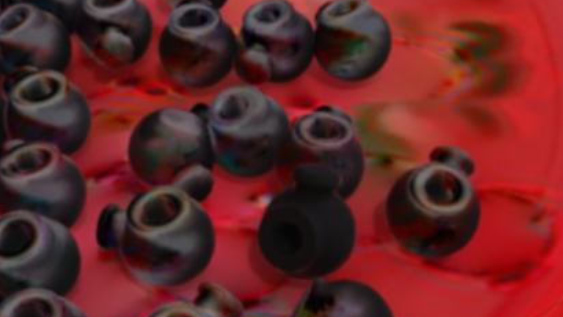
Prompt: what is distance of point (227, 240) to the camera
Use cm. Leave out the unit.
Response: 15.8

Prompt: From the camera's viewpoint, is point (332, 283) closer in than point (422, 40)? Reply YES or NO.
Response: YES.

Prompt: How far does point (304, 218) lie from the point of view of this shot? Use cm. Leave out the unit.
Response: 14.0

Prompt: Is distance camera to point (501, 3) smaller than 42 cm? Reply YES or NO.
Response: YES.

